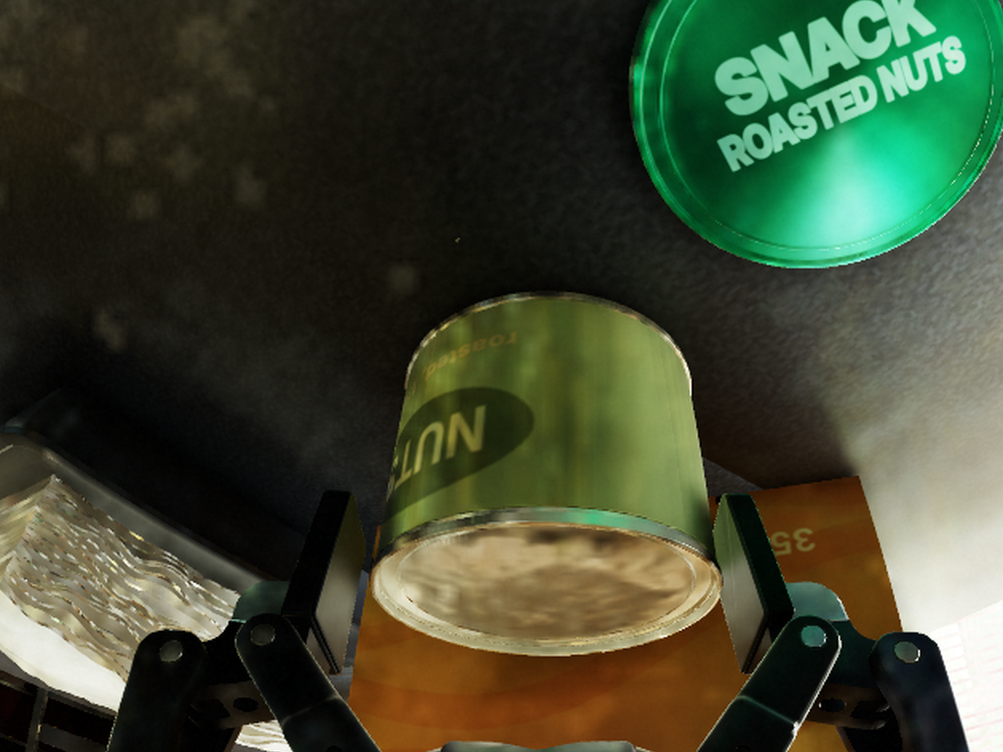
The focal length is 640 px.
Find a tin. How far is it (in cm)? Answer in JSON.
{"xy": [583, 444], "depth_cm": 12.9}
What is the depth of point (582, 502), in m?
0.120
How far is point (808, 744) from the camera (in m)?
0.162
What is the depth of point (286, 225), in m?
0.146
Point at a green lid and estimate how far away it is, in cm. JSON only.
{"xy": [850, 87], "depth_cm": 10.9}
